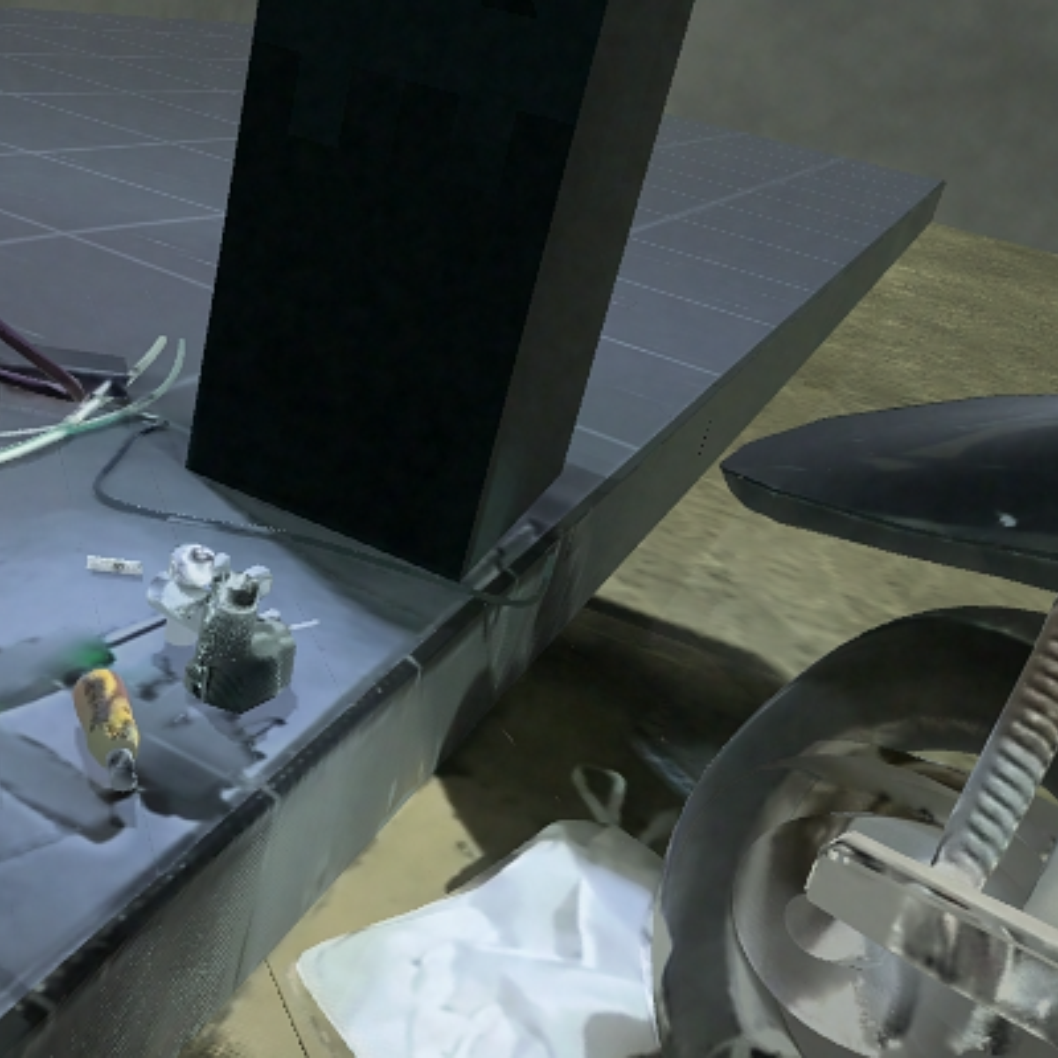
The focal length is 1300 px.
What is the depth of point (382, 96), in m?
0.894
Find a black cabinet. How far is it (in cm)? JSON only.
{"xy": [435, 345], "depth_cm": 92.8}
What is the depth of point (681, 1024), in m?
0.733
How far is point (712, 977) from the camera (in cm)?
73.3
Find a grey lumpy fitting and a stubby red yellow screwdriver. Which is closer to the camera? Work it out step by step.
Grey lumpy fitting: pixel (231, 659), depth ≈ 76.0 cm
Stubby red yellow screwdriver: pixel (109, 726), depth ≈ 68.2 cm
Compare the depths: 68.2 < 76.0
Closer to the camera: stubby red yellow screwdriver
